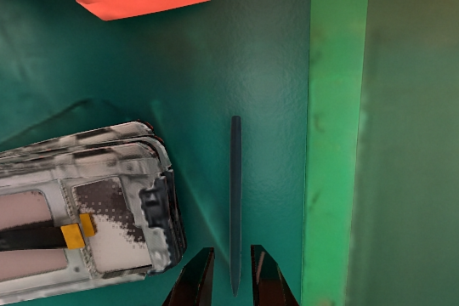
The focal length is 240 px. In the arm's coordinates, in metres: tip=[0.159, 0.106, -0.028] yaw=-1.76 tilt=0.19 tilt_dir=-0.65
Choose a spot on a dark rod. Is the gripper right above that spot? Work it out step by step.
Dark rod: pixel (236, 237)
Where the gripper would land: (231, 215)
Offset right in the picture ≈ 0.003 m
Offset up in the picture ≈ -0.014 m
Picture right, in the arm's axes = (cos(yaw), sin(yaw)) = (cos(-1.76), sin(-1.76)) = (-0.188, -0.982)
Picture up, in the arm's axes = (-sin(yaw), cos(yaw)) = (0.982, -0.188)
Move = offset right · picture right + offset up · picture up = 0.003 · (-0.188, -0.982) + (-0.014) · (0.982, -0.188) = (-0.014, 0.000) m
Goal = tip + move = (0.159, 0.106) + (-0.014, 0.000) = (0.145, 0.106) m
Distance to move = √((-0.014)² + 0.000²) = 0.014 m
Lined up (within 0.02 m)? 0.014 < 0.02, so yes
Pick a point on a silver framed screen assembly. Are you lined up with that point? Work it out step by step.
Silver framed screen assembly: pixel (24, 261)
Where the gripper would land: (231, 215)
Offset right in the picture ≈ -0.108 m
Offset up in the picture ≈ -0.018 m
Picture right, in the arm's axes = (cos(yaw), sin(yaw)) = (cos(-1.76), sin(-1.76)) = (-0.188, -0.982)
Picture up, in the arm's axes = (-sin(yaw), cos(yaw)) = (0.982, -0.188)
Move = offset right · picture right + offset up · picture up = -0.108 · (-0.188, -0.982) + (-0.018) · (0.982, -0.188) = (0.003, 0.109) m
Goal = tip + move = (0.159, 0.106) + (0.003, 0.109) = (0.162, 0.215) m
Distance to move = √(0.003² + 0.109²) = 0.109 m
Lined up (within 0.02 m)? 0.109 ≥ 0.02, so no
